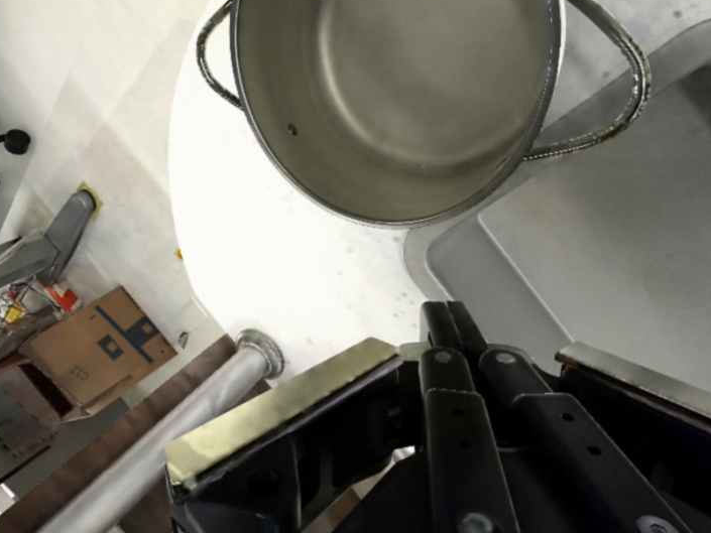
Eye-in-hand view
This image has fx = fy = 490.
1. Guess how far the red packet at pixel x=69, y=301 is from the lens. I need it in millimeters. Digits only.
1615
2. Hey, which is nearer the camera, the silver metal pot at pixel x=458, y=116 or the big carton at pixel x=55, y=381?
silver metal pot
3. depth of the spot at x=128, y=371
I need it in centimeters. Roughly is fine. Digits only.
138
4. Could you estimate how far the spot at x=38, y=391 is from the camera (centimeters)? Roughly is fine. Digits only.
151
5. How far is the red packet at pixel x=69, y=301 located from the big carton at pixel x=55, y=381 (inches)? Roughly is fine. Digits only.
17
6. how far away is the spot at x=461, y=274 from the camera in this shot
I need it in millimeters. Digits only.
290
